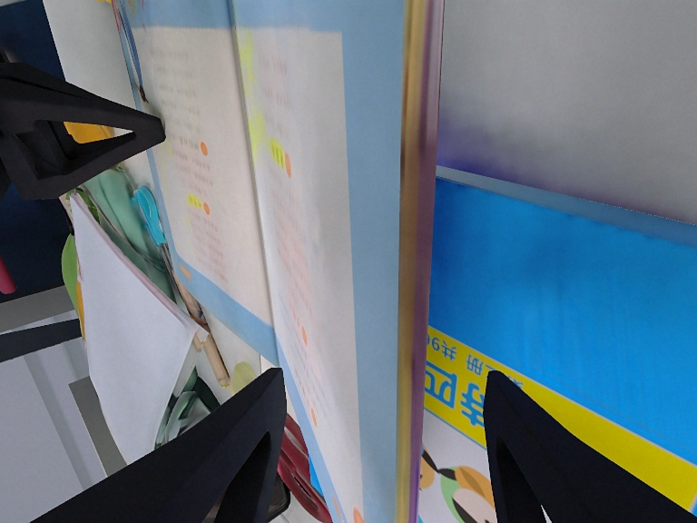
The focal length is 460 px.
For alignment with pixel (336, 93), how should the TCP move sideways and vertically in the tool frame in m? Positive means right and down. (-0.009, -0.068)
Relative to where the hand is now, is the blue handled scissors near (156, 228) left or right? left
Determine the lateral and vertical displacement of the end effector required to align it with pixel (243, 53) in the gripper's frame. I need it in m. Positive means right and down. (-0.061, -0.069)
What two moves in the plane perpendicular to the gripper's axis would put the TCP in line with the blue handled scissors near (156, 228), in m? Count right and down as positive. (-0.219, 0.086)
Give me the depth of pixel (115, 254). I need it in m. 0.422
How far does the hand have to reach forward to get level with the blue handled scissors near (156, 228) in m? 0.300
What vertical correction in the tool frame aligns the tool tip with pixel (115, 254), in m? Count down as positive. 0.109
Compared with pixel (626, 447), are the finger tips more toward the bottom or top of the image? top
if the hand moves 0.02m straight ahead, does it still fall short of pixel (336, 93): no
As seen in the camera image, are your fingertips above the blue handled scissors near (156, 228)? no
